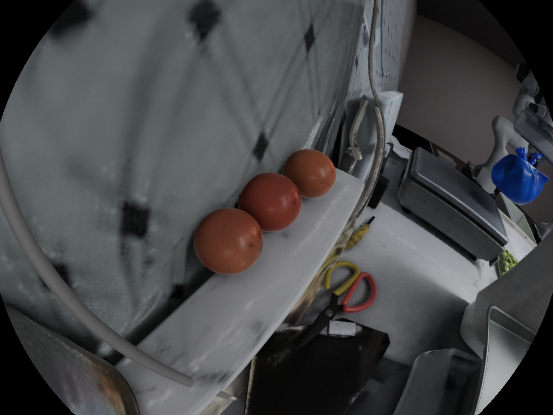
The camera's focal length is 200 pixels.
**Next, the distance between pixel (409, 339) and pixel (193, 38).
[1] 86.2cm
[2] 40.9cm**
2

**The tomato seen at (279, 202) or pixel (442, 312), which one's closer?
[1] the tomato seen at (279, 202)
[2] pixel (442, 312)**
1

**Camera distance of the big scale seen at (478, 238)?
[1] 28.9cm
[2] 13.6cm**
1

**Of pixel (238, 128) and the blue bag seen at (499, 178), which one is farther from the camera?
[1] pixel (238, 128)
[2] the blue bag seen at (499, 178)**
2

